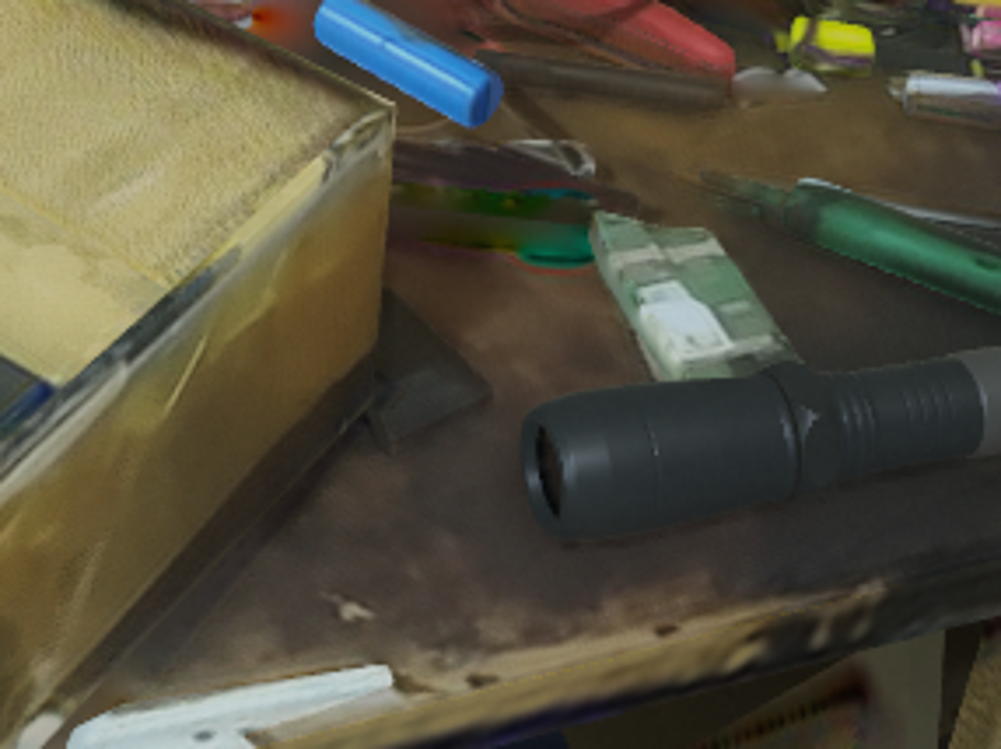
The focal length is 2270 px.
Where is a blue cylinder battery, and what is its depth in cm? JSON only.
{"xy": [442, 71], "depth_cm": 70.7}
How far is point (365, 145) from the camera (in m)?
0.538
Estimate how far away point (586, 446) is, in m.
0.563
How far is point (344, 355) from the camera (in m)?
0.582
